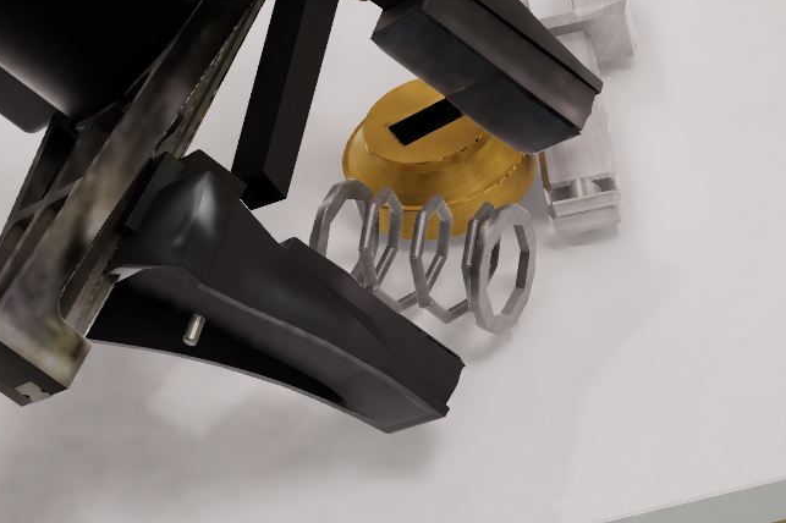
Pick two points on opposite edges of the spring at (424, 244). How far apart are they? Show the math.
Actual span ≈ 2.5 cm
Edge pixels: (409, 307), (437, 194)
Span in the image = √((437 − 409)² + (307 − 194)²) = 116 px
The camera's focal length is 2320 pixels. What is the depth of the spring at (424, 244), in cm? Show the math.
Depth = focal length × actual span ÷ span in the image = 2320 × 2.5 ÷ 116 = 50.0 cm
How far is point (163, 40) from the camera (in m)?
0.417
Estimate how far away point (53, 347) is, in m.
0.403
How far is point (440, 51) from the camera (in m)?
0.468
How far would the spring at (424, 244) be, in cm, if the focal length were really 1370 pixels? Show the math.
Depth = focal length × actual span ÷ span in the image = 1370 × 2.5 ÷ 116 = 29.5 cm
